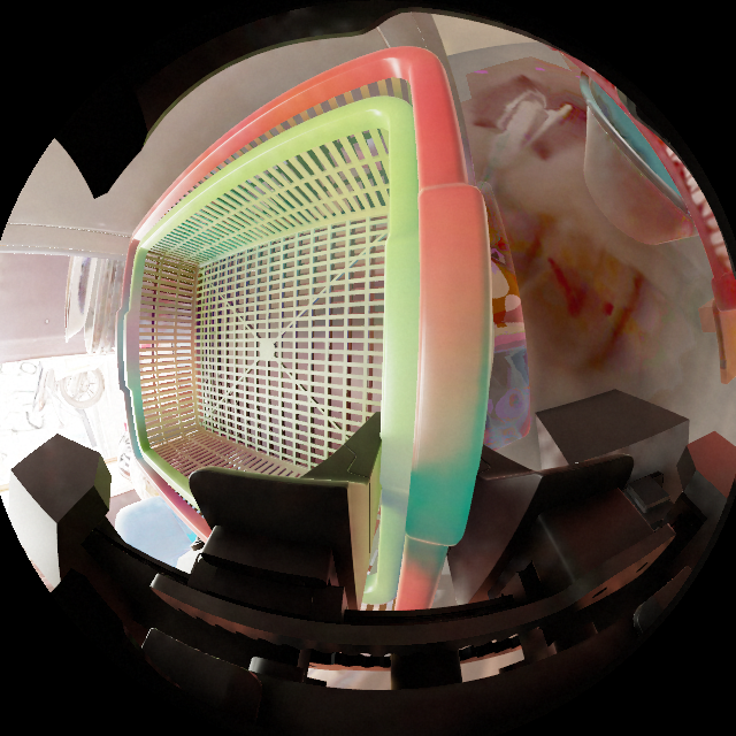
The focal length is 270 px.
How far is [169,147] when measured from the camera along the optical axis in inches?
4.95

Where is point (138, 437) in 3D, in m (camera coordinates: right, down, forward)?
(-0.245, 0.074, 0.206)

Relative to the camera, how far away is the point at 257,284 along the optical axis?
21.1 cm

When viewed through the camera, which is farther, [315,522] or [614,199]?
[614,199]

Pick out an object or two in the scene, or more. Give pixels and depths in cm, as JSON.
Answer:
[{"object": "red plastic basket", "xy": [451, 313], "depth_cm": 5.1}, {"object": "green plastic basket", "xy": [399, 299], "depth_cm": 7.3}]

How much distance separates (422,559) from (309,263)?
189 millimetres

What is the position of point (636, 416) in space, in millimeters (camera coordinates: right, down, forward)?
(279, 51, 175)

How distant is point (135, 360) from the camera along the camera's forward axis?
0.664 ft

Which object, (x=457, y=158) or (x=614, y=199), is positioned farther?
(x=614, y=199)

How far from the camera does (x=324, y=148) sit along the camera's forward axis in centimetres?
11.0

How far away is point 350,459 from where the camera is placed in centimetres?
6.6

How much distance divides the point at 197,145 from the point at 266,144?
12.5 centimetres

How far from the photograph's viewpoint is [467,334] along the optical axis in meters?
0.050

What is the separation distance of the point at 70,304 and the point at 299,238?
1.386 ft

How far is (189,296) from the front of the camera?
25.7cm

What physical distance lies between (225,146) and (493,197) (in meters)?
0.383

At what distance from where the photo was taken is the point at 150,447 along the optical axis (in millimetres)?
211
